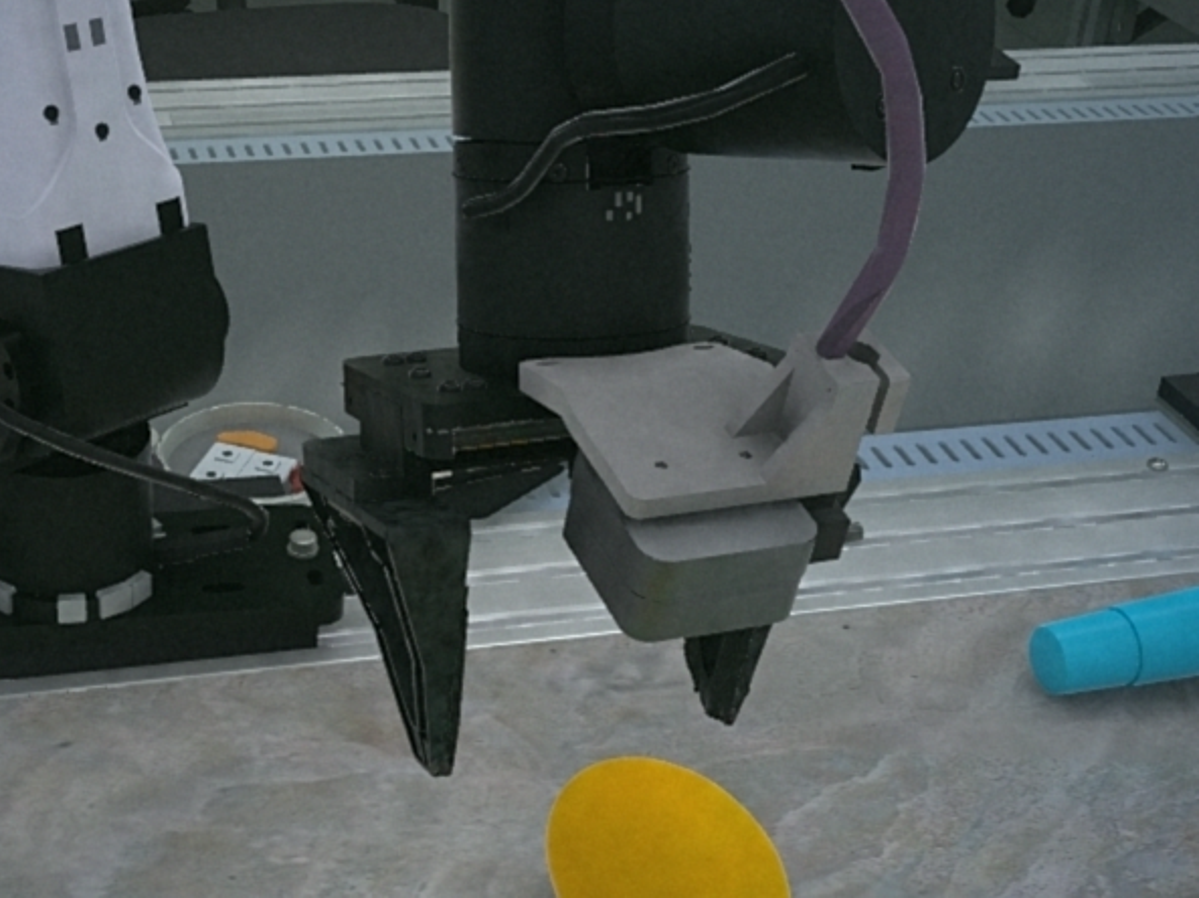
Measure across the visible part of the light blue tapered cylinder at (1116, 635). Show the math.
Real size ≈ 3.0 cm
Opposite edges: (1110, 607), (1128, 687)
Apparent size = √((1128 - 1110)² + (687 - 607)²) = 82 px
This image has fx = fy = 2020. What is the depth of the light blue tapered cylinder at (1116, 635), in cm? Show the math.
Distance from the camera = focal length × real size / apparent size = 2020 × 3.0 / 82 = 73.9 cm
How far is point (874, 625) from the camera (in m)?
0.78
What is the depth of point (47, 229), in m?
0.64
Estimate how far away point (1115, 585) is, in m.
0.81
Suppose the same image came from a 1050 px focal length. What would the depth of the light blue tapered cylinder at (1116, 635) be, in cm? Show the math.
Distance from the camera = focal length × real size / apparent size = 1050 × 3.0 / 82 = 38.4 cm
